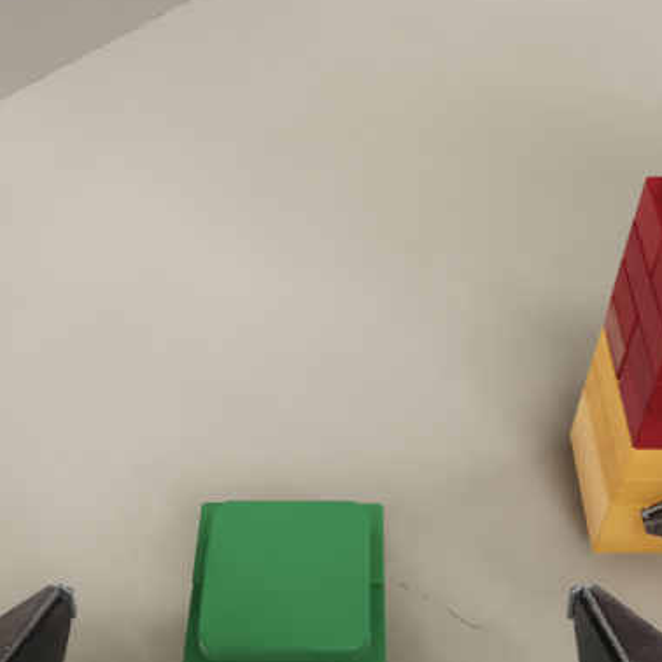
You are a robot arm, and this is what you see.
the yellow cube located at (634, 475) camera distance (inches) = 7
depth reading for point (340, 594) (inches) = 6
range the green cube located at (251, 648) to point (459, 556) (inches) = 3
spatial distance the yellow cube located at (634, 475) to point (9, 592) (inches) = 5
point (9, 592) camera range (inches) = 8
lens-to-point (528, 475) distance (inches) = 9
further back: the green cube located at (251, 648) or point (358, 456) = point (358, 456)
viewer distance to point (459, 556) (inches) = 8
